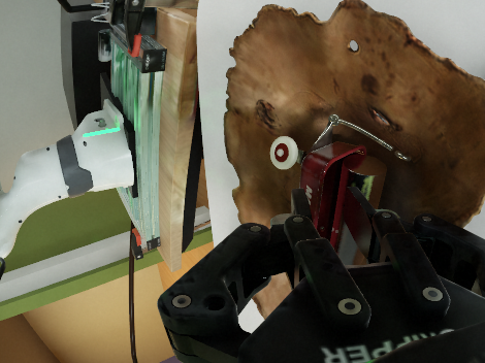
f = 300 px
What's the sideways correction so the jaws line up with the point at 273,109 (cm)?
Answer: 2.6cm left.
Which way should you move, and how far in each direction, so you point directly at the point at 308,34 (cm)?
Answer: 0.7cm left, 9.8cm up.
Work out how far left or right the point at 211,154 is from the claw. I need it in cm.
Answer: 10.8cm left.
how far away is the point at 308,34 from the camera in this shot
I need it in cm.
Answer: 16.5cm.
